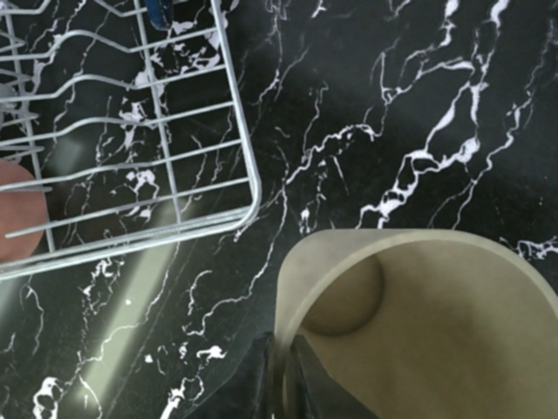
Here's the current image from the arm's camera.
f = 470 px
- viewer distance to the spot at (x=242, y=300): 373 mm
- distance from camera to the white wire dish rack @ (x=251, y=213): 255 mm
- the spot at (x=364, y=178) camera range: 364 mm
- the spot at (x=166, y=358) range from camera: 380 mm
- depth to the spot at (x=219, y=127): 382 mm
